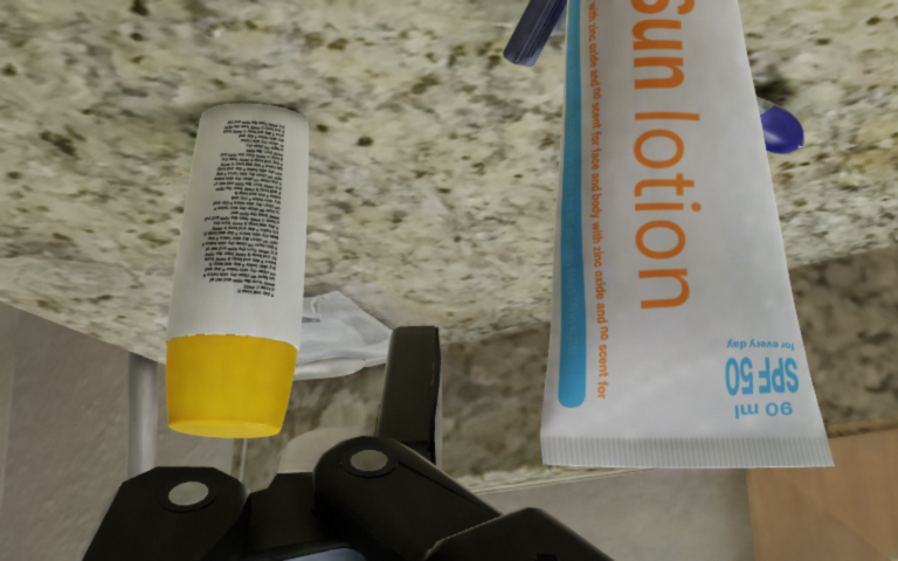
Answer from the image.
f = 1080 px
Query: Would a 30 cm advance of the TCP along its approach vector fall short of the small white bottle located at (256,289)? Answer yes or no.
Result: no
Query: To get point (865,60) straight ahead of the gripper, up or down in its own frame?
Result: up
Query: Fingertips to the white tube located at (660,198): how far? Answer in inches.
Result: about 1.9 in
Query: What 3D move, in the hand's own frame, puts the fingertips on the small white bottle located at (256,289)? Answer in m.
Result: left: 0.102 m, down: 0.054 m, forward: 0.165 m
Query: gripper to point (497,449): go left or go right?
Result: left
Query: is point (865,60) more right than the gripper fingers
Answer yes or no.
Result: yes
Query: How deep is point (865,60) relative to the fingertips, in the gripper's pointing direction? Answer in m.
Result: about 0.198 m
